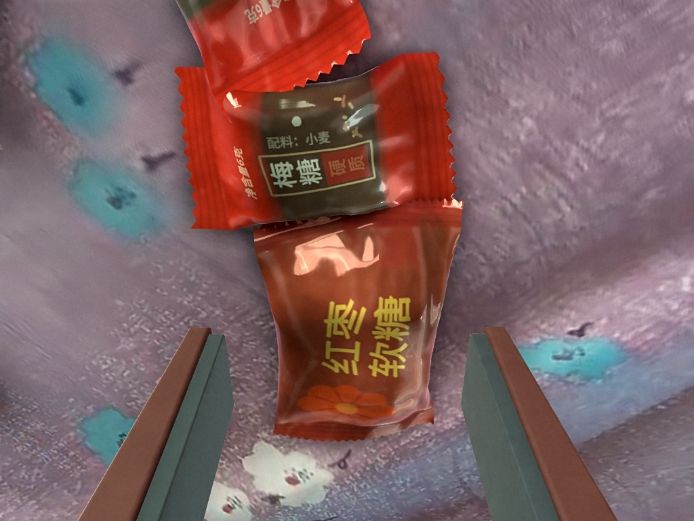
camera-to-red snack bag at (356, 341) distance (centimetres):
12.3
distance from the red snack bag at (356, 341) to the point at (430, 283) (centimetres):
2.2
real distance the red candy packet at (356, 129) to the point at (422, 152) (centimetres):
1.7
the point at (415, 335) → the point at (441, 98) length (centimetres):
5.3
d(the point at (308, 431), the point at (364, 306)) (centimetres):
5.3
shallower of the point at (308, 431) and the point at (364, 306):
point at (364, 306)
